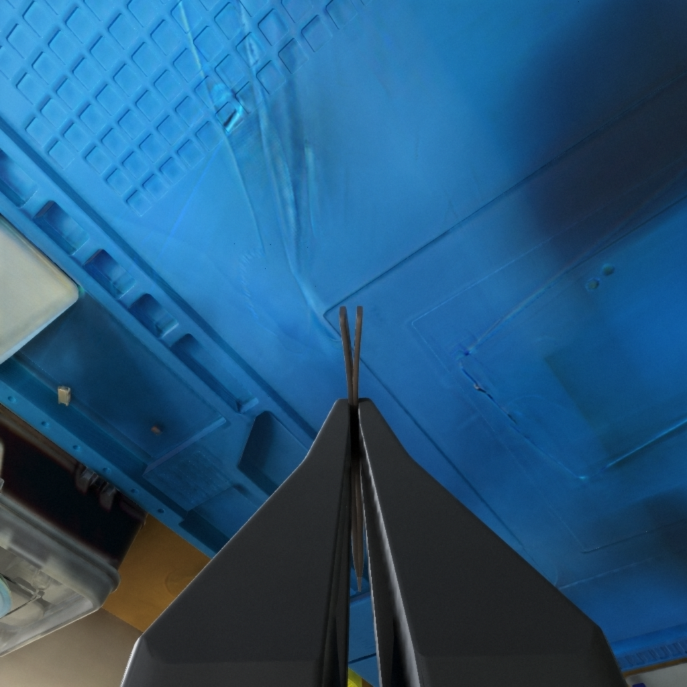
### Does pixel (x=291, y=335) sit on the left-hand side of the gripper in this picture?
[A] Yes
[B] No
[A]

### What's the z-distance of pixel (x=676, y=402) from the camera?
[A] 6.5 inches
[B] 9.8 inches
[A]

### Pixel (x=291, y=335) — how far ahead of the fingertips along the approach axis?
[A] 2.9 inches
[B] 1.9 inches
[B]

### Is pixel (x=676, y=402) rightward of where the gripper currently is?
[A] No
[B] Yes
[B]

### left or right for pixel (x=155, y=210)
[A] left
[B] right
[A]

